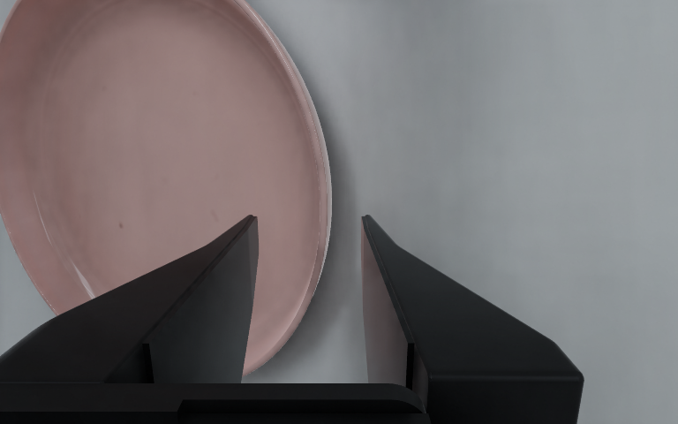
Operator: Distance of the surface at x=25, y=354 from the lens?
Robot: 61 mm
Operator: Let me know the depth of the surface at x=74, y=43.
Robot: 220 mm
Operator: distance from camera to the surface at x=330, y=160?
Robot: 187 mm
